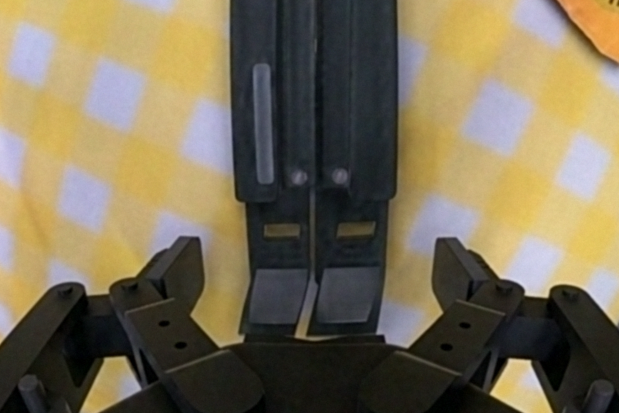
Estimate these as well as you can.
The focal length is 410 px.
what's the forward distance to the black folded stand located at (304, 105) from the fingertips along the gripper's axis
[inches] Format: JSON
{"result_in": 0.7}
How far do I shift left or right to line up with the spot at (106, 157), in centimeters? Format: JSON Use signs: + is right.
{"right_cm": -9.8}
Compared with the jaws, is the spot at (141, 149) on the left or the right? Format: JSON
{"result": "left"}
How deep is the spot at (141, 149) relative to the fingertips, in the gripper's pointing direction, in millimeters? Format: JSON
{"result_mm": 30}
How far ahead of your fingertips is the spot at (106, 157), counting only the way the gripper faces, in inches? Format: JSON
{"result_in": 1.2}
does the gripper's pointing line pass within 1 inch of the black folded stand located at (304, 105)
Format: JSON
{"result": false}
